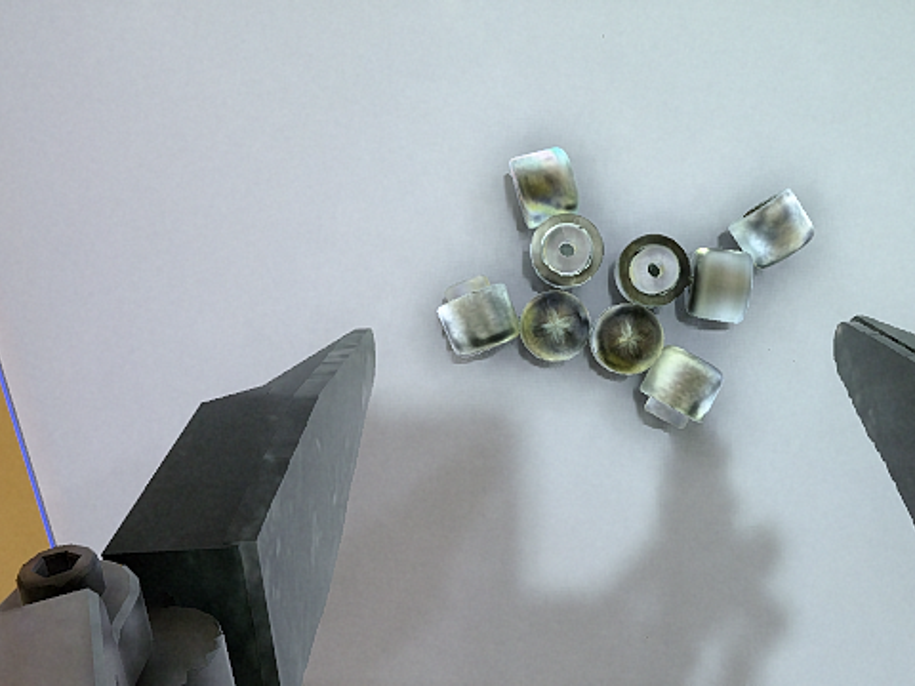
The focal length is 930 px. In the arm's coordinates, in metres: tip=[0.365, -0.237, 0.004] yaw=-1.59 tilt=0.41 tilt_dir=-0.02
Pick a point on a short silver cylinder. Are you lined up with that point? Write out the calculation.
Short silver cylinder: pixel (536, 180)
Going straight down, the gripper lands at: (585, 337)
Gap right in the image ≈ -0.009 m
Gap up in the image ≈ 0.032 m
Image right, in the arm's axes = (cos(yaw), sin(yaw)) = (cos(-1.59), sin(-1.59)) = (-0.019, -1.000)
Image up, in the arm's axes = (-sin(yaw), cos(yaw)) = (1.000, -0.019)
Move = gap right × image right + gap up × image up = -0.009 × (-0.019, -1.000) + 0.032 × (1.000, -0.019) = (0.032, 0.008) m
Target = tip + move = (0.365, -0.237) + (0.032, 0.008) = (0.397, -0.229) m
Distance to move = √(0.032² + 0.008²) = 0.033 m
Lined up (within 0.02 m)? 0.033 ≥ 0.02, so no
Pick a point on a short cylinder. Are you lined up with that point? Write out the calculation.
Short cylinder: pixel (572, 231)
Going straight down, the gripper lands at: (585, 337)
Gap right in the image ≈ -0.002 m
Gap up in the image ≈ 0.021 m
Image right, in the arm's axes = (cos(yaw), sin(yaw)) = (cos(-1.59), sin(-1.59)) = (-0.019, -1.000)
Image up, in the arm's axes = (-sin(yaw), cos(yaw)) = (1.000, -0.019)
Move = gap right × image right + gap up × image up = -0.002 × (-0.019, -1.000) + 0.021 × (1.000, -0.019) = (0.021, 0.002) m
Target = tip + move = (0.365, -0.237) + (0.021, 0.002) = (0.386, -0.235) m
Distance to move = √(0.021² + 0.002²) = 0.021 m
Lined up (within 0.02 m)? 0.021 ≥ 0.02, so no
